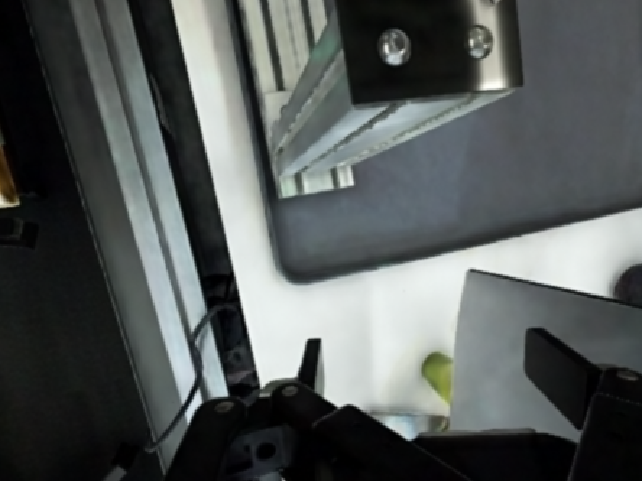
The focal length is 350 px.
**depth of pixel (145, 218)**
~51.1 centimeters

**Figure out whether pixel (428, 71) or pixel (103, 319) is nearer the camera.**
Pixel (428, 71)

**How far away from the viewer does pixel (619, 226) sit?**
~53.3 centimeters

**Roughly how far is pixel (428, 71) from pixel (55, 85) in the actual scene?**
~67.3 centimeters

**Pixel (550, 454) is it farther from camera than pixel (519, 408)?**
No

